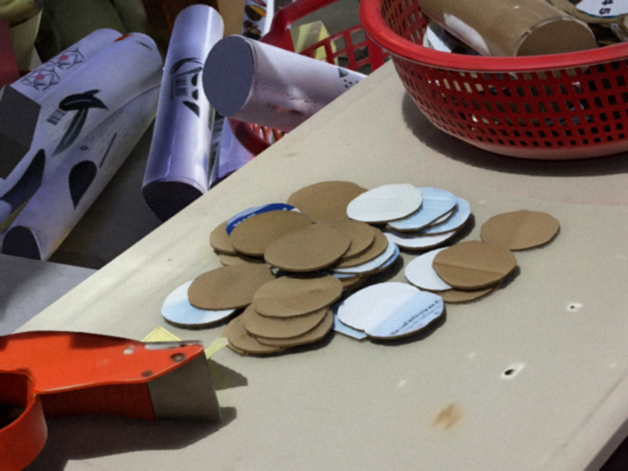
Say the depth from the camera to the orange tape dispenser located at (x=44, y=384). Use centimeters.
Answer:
98.2 cm.
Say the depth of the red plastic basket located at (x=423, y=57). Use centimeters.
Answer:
119.4 cm.
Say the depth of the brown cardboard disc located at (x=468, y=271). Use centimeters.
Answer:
111.4 cm.
